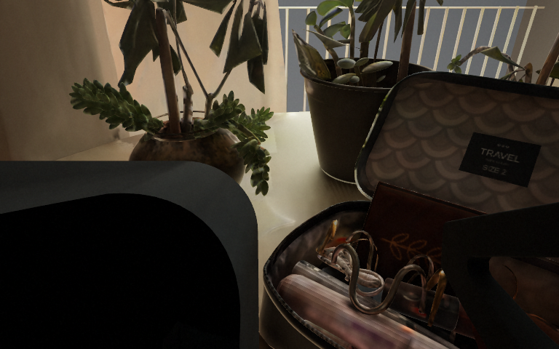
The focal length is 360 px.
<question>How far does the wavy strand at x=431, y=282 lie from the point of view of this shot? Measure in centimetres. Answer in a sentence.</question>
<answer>From where the picture was taken, the wavy strand at x=431, y=282 is about 20.0 cm away.</answer>
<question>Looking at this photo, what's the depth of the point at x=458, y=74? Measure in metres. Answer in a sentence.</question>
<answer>Relative to the camera, the point at x=458, y=74 sits at a depth of 0.280 m.</answer>
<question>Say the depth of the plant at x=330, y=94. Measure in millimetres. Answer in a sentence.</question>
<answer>The plant at x=330, y=94 sits 336 mm from the camera.</answer>
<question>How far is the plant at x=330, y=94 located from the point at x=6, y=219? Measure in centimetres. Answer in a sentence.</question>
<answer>From the plant at x=330, y=94 to the point at x=6, y=219 it is 32.4 cm.</answer>
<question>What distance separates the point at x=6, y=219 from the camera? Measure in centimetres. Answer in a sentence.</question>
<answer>The z-distance from the camera to the point at x=6, y=219 is 3.0 cm.</answer>
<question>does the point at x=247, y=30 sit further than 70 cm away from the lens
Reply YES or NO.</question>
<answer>NO</answer>
